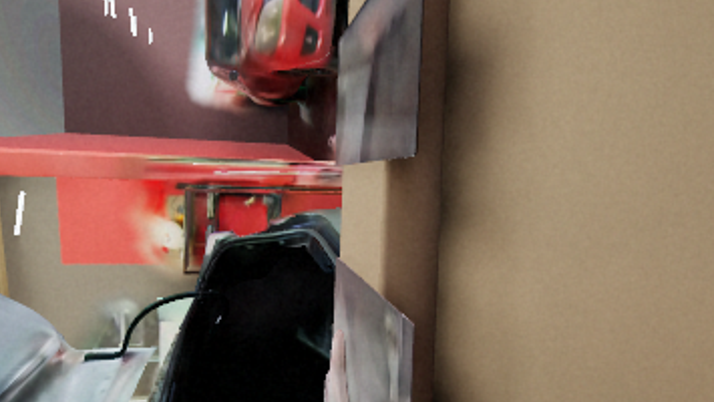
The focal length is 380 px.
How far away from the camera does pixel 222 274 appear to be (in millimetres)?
1505

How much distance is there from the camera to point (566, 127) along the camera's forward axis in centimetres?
12.0

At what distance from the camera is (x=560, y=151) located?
0.122m

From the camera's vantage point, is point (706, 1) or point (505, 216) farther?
point (505, 216)

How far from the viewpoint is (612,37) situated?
0.106 metres

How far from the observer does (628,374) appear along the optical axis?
4.03 inches

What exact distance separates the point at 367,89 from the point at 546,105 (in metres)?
0.096

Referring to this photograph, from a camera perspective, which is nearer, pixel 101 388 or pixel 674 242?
pixel 674 242

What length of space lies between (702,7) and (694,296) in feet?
0.200

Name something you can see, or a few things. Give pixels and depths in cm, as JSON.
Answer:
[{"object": "thin grey sheet", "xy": [373, 336], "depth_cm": 18.5}, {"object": "pinkish-white blob", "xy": [338, 396], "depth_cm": 22.7}]

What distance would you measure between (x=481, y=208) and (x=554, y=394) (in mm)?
67

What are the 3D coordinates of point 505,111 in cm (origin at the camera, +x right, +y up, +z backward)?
(5.3, 3.3, -14.6)

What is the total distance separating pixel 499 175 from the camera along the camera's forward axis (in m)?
0.149

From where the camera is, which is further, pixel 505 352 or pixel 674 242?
pixel 505 352

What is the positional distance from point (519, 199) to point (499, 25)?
0.222ft

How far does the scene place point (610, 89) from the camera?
107mm

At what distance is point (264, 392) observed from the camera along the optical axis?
159.1 centimetres

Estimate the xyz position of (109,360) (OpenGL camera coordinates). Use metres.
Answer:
(-0.934, -0.598, -1.348)
